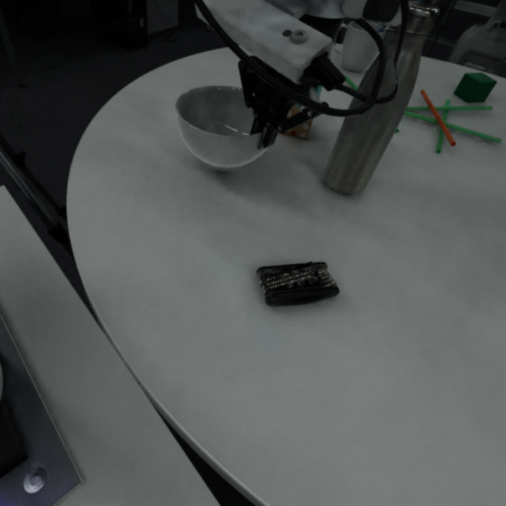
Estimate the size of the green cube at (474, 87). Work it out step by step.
True size ≈ 7.8 cm
Edges: (466, 102), (483, 73)
Size in the image = √((483 − 466)² + (102 − 73)²) = 34 px
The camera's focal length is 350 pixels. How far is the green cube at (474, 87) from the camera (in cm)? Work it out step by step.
Distance from the camera = focal length × true size ÷ size in the image = 350 × 7.8 ÷ 34 = 80.3 cm
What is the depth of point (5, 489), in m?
0.268
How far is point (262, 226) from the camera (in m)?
0.497
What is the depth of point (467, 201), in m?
0.569
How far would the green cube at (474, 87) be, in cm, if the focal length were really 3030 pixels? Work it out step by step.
Distance from the camera = focal length × true size ÷ size in the image = 3030 × 7.8 ÷ 34 = 695.1 cm
